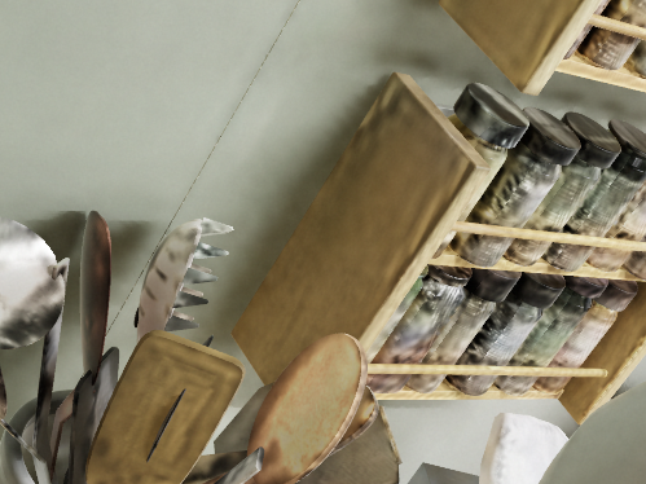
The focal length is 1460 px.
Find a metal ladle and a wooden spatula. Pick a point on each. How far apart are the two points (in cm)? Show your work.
Metal ladle: pixel (18, 309), depth ≈ 78.4 cm
Wooden spatula: pixel (218, 381), depth ≈ 78.0 cm
Offset across the image ≈ 11.4 cm
Depth offset = 78.4 − 78.0 = 0.4 cm
Distance = √(offset across the image² + depth offset²) = √(11.4² + 0.4²) = 11.4 cm
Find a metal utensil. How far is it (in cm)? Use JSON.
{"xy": [237, 475], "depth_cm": 83.2}
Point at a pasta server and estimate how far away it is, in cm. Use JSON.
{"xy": [155, 295], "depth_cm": 86.3}
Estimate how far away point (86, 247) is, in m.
0.853
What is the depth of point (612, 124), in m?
1.020
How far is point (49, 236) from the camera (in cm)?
87.2
